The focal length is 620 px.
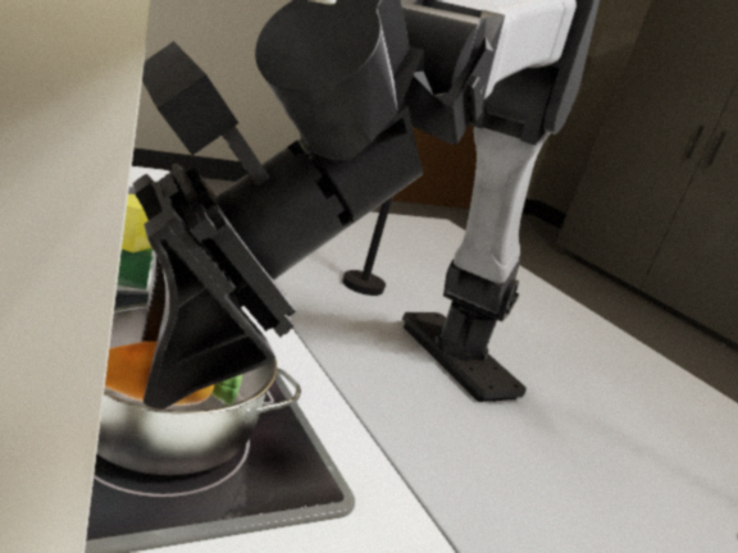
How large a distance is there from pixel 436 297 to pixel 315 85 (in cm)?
80.0

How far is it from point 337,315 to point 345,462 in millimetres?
479

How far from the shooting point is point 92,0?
17.9 cm

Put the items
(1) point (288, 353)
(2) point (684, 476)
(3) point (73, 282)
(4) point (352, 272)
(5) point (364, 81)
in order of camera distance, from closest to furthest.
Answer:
1. (3) point (73, 282)
2. (5) point (364, 81)
3. (1) point (288, 353)
4. (2) point (684, 476)
5. (4) point (352, 272)

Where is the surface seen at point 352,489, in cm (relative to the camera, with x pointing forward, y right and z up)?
(38.1, -1.0, -13.0)

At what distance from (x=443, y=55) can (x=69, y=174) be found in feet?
0.706

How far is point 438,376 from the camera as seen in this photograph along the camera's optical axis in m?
0.789

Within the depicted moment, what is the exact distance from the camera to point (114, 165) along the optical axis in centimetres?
20.2

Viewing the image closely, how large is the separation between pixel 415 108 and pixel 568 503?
0.447 metres

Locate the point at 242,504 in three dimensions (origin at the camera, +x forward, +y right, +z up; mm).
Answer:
(339, -69, -125)

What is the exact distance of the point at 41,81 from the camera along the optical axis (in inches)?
7.13

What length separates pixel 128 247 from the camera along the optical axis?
1.712 ft

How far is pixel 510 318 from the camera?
1.044 m

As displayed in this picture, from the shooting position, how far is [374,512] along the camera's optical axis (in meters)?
0.368

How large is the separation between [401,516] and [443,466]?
0.851 ft

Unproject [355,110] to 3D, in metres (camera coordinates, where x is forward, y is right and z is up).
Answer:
(0.277, -0.006, 0.074)

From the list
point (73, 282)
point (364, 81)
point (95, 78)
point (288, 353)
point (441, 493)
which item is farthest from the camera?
point (441, 493)

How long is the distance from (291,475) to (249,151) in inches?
7.55

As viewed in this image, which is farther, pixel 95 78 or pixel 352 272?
pixel 352 272

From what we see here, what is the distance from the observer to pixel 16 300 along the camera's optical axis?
0.205 metres

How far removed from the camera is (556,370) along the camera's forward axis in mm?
901

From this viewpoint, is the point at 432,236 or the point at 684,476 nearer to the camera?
the point at 684,476

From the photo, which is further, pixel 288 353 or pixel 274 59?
pixel 288 353
